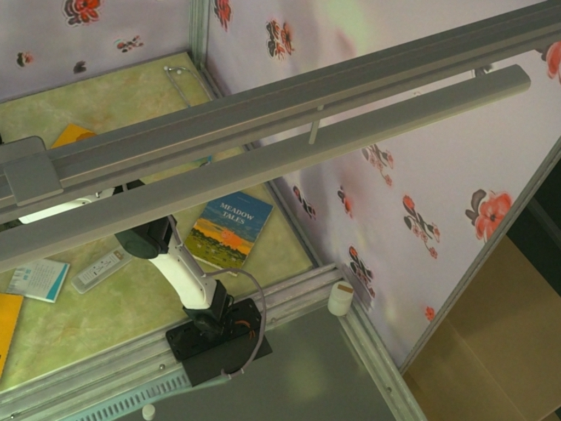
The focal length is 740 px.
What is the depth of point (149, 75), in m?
1.909
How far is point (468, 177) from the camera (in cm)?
111.6
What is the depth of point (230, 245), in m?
1.651
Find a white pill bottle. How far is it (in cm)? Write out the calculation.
Location: (341, 308)
Edges: (328, 301), (349, 307)
Apparent size = √((349 − 328)² + (307 − 301)²) = 22 px
Actual size ≈ 4.7 cm
Depth = focal length × actual size / apparent size = 740 × 4.7 / 22 = 158.1 cm
